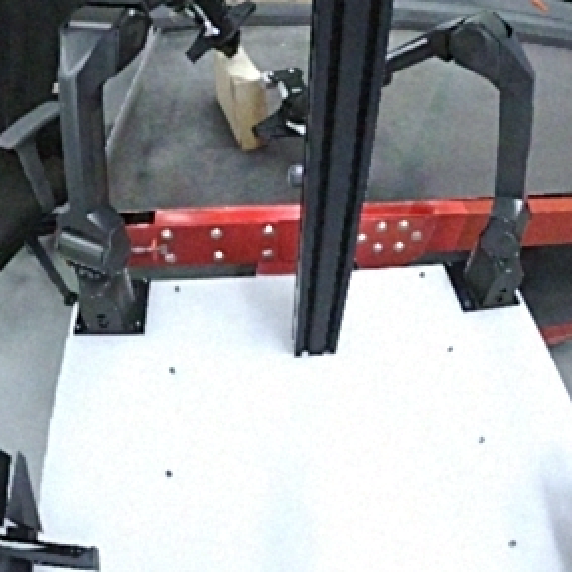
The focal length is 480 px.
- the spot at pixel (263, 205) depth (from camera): 81.4 centimeters
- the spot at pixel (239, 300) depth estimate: 74.0 centimeters
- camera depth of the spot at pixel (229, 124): 98.3 centimeters
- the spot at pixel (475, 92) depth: 114.9 centimeters
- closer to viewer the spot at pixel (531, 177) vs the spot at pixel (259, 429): The spot at pixel (259, 429)
